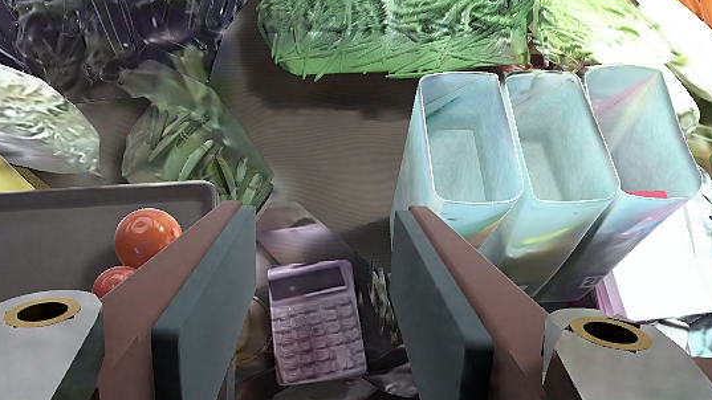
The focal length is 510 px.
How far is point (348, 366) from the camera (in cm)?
60.8
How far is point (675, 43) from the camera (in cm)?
69.6
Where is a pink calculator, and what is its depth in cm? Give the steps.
Position in the image: (313, 302)
Edges: (311, 262), (322, 381)
Span in the image = √((322 − 311)² + (381 − 262)²) = 120 px
Real span ≈ 14.8 cm
Distance from the camera = focal length × real span / span in the image = 510 × 14.8 / 120 = 62.9 cm
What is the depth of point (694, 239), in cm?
63.0
